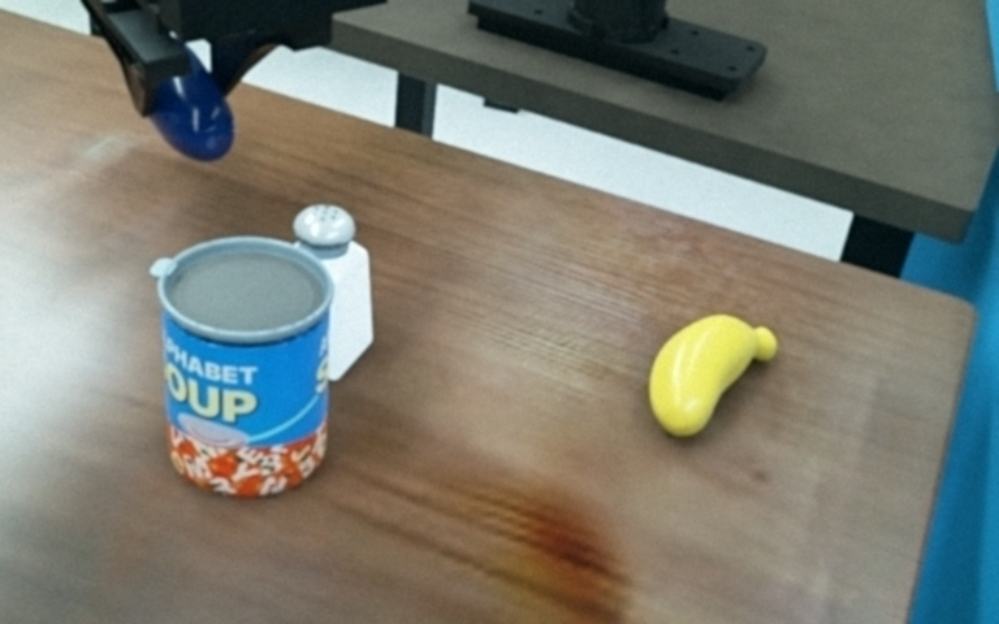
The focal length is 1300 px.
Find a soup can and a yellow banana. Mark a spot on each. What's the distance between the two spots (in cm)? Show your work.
Soup can: at (276, 272), depth ≈ 52.7 cm
Yellow banana: at (713, 359), depth ≈ 59.3 cm
Difference in the image plane ≈ 19.1 cm
Depth difference = 59.3 − 52.7 = 6.6 cm
Distance = √(difference in the image plane² + depth difference²) = √(19.1² + 6.6²) = 20.2 cm
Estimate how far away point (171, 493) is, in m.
0.53
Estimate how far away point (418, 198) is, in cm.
74.1
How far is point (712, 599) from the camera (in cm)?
51.3
